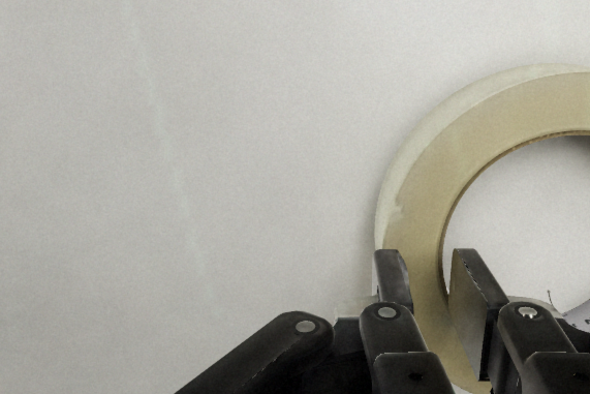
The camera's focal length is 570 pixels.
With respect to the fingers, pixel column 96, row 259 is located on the left.
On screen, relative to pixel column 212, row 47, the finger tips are lower.
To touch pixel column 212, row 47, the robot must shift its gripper 6.5 cm left, 6.7 cm up and 3.2 cm forward.
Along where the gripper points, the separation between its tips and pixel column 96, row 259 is 3.2 cm.
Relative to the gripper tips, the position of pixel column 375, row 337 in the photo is lower.
